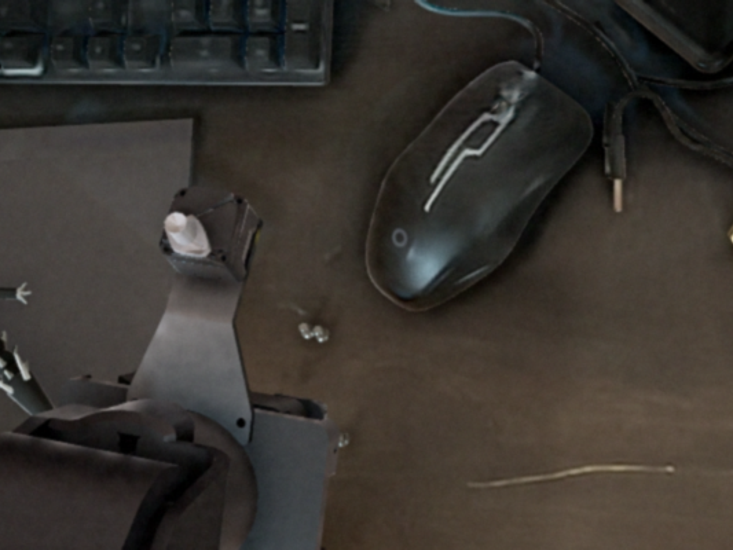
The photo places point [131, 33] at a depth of 78.8 cm.
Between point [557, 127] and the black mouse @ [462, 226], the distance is 6.4 cm.
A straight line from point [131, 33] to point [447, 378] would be 23.4 cm long.
